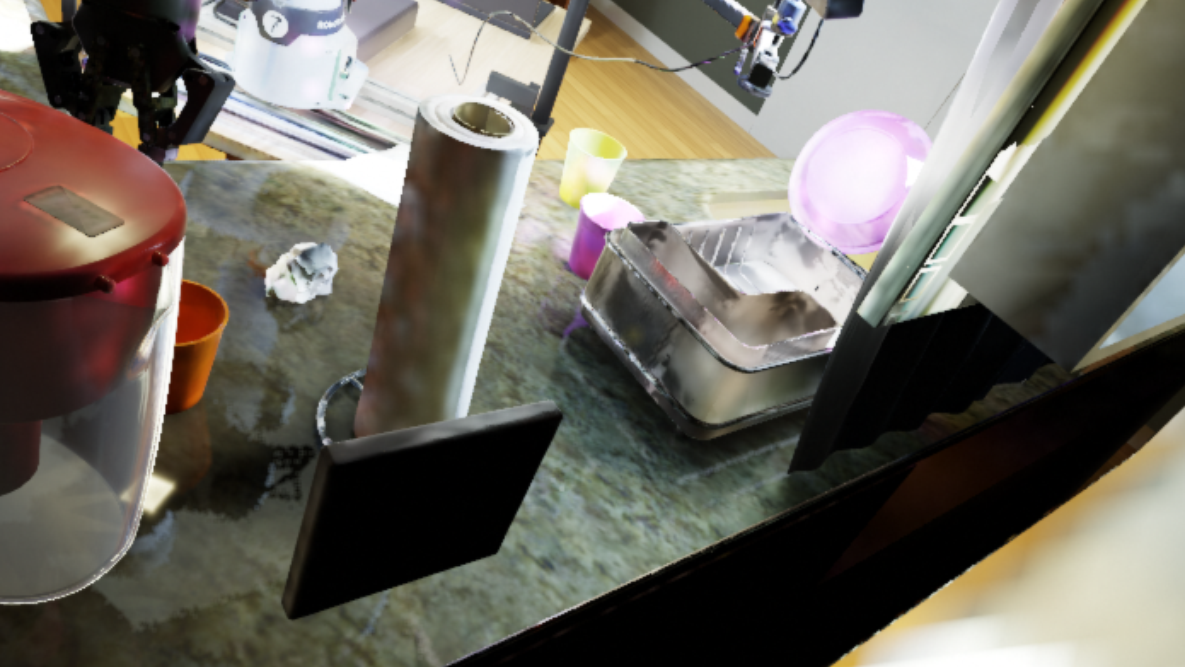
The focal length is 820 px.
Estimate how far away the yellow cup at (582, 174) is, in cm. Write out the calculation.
Physical size: about 11.1 cm
Endpoints: (568, 204), (603, 133)
Apparent size = sqrt((603 - 568)^2 + (204 - 133)^2) = 79 px
Distance from the camera = focal length * physical size / apparent size = 820 * 11.1 / 79 = 115.2 cm
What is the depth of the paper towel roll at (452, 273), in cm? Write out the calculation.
Physical size: about 8.0 cm
Endpoints: (387, 260), (499, 283)
Apparent size = sqrt((499 - 387)^2 + (283 - 260)^2) = 114 px
Distance from the camera = focal length * physical size / apparent size = 820 * 8.0 / 114 = 57.5 cm
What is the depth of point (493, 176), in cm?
52.8
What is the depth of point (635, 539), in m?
0.693
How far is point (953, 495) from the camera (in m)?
1.421
